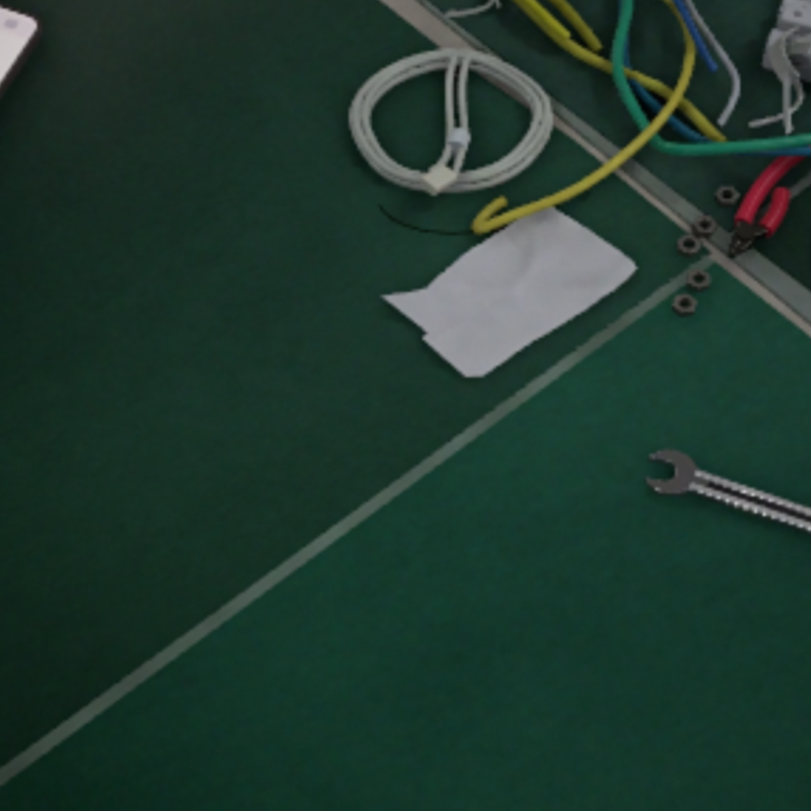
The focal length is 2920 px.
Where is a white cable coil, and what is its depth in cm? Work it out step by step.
Pixel: (423, 63)
Edge pixels: (354, 140), (549, 101)
Size in the image = √((549 - 354)² + (140 - 101)²) = 199 px
Actual size ≈ 11.2 cm
Depth = focal length · actual size / size in the image = 2920 · 11.2 / 199 = 164.3 cm
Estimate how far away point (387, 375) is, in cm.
150.7
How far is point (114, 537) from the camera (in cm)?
143.7
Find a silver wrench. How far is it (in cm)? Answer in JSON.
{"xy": [786, 517], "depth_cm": 146.5}
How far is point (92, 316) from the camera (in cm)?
151.6
